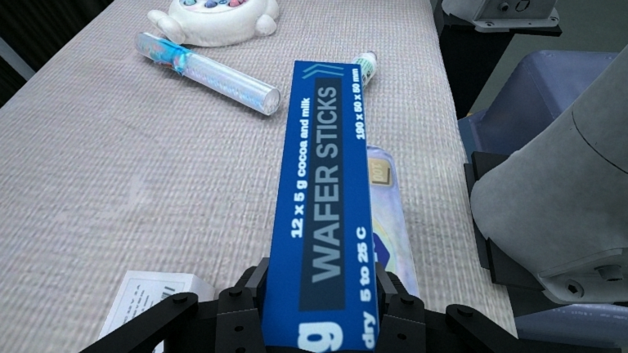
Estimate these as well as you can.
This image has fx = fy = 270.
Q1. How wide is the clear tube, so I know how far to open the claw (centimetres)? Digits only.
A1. 4

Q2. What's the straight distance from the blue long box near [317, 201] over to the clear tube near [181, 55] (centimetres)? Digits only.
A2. 43

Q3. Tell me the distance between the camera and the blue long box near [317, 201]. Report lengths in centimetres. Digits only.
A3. 14

